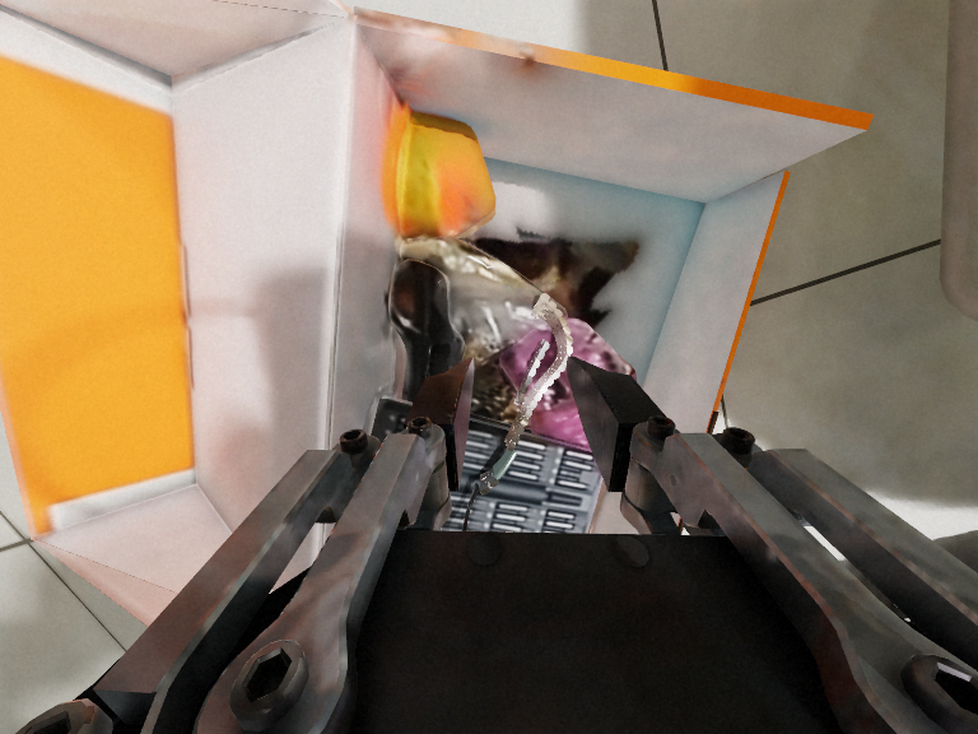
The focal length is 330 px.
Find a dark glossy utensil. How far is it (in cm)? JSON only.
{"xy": [419, 287], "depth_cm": 17.4}
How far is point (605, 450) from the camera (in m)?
0.085
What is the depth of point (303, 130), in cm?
12.0
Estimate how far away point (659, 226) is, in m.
0.208
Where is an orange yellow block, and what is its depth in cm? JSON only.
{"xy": [437, 145], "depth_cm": 15.5}
